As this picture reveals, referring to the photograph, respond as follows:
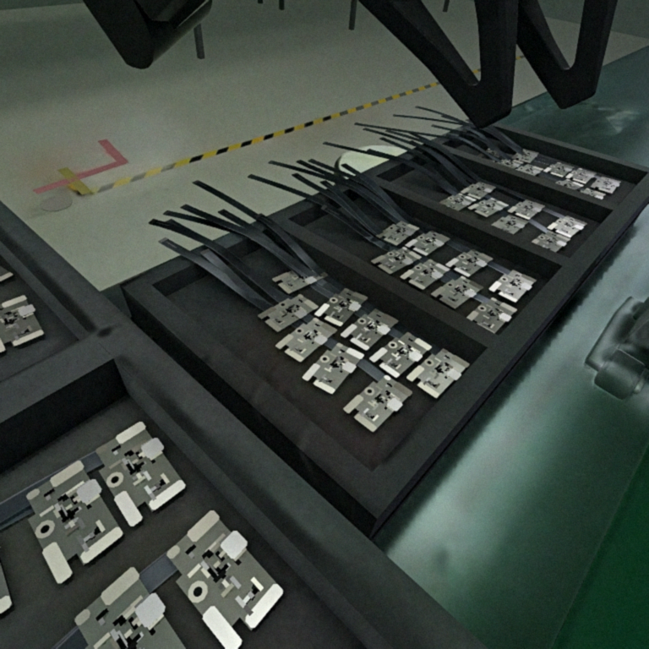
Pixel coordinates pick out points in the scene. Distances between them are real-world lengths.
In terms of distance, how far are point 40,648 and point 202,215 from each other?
0.930 ft

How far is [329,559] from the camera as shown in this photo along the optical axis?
117 mm

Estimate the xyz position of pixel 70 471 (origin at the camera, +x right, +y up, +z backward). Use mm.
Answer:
(-93, -54, -155)

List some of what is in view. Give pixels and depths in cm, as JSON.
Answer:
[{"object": "circuit board", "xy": [122, 601], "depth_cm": 12.7}]

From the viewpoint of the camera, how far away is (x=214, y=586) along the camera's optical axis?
0.130m

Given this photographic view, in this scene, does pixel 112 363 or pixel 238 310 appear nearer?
pixel 112 363

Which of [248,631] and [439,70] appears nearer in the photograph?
[248,631]

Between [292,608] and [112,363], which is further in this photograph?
[112,363]

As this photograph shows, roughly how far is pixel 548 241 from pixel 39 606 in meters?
0.393

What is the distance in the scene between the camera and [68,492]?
0.149 meters

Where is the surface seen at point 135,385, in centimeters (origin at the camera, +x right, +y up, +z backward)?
(-7.3, -2.4, -16.3)

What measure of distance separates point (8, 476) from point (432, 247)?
305 millimetres

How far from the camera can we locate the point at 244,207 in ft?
1.169

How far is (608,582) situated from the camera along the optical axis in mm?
216

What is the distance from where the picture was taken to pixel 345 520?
12.5cm

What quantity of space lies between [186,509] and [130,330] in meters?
0.077

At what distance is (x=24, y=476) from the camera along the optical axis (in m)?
0.156

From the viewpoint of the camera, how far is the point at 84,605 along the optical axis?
128mm
